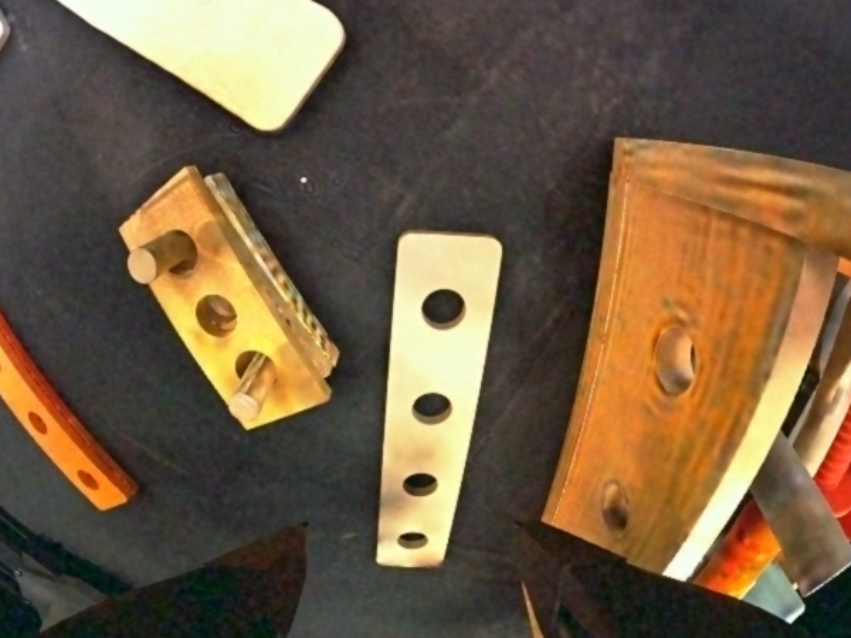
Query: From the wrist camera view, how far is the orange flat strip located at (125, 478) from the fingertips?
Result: 14.6 centimetres
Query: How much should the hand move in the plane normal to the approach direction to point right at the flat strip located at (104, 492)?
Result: 14.4 centimetres to the left, then 4.1 centimetres down
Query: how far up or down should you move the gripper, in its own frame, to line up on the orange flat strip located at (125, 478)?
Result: 3.5 centimetres down
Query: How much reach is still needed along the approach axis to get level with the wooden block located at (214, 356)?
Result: 2.2 centimetres
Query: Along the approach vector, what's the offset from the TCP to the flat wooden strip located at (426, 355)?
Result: 3.9 centimetres
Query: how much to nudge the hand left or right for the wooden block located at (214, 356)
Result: 5.5 centimetres to the left
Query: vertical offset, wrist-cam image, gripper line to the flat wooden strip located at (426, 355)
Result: 3.6 centimetres up
